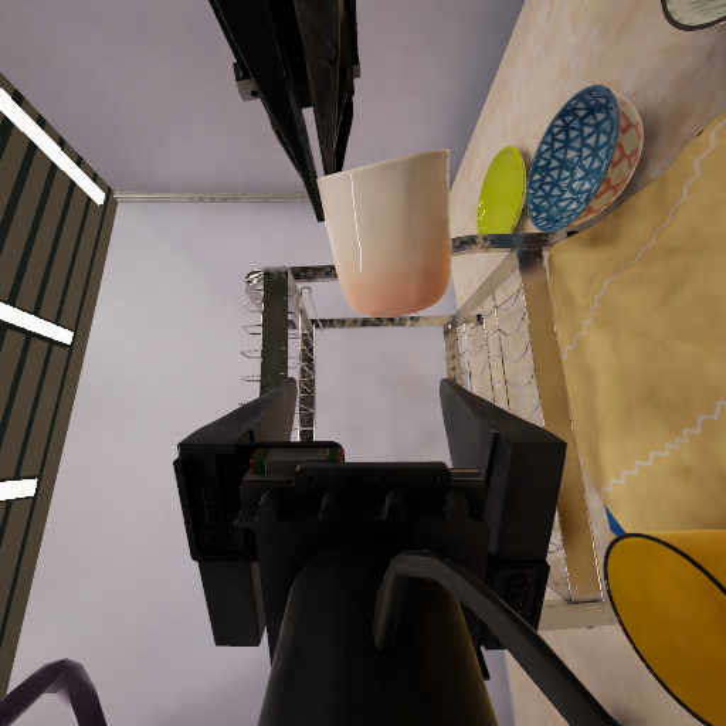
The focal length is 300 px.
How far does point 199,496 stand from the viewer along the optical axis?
0.110 meters

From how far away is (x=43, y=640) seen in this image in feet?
1.876

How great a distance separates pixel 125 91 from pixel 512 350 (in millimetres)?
905

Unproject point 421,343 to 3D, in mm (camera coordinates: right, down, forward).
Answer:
(150, -49, 759)

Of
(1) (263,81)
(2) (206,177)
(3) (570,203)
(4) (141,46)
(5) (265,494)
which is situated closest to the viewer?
(5) (265,494)

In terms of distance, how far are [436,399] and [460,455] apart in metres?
0.584

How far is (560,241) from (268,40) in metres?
0.350

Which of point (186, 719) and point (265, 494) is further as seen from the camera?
point (186, 719)

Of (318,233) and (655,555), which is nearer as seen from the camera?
(655,555)

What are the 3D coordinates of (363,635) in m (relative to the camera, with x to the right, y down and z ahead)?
(0.000, 0.062, 0.067)

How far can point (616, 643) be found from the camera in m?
0.315

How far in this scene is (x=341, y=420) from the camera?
2.305 ft

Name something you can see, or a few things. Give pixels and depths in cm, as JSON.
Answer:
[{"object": "silver dish rack", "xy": [577, 606], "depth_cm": 27.2}, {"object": "pink mug", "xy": [411, 247], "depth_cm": 17.9}, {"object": "bright green plate", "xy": [491, 216], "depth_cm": 54.8}, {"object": "blue patterned bowl", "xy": [577, 160], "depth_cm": 32.5}]

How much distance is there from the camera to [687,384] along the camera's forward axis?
0.225 metres

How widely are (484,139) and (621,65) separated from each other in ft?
1.057

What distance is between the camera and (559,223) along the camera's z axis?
32.6 centimetres

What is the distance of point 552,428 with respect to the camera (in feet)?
0.988

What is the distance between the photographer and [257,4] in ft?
0.419
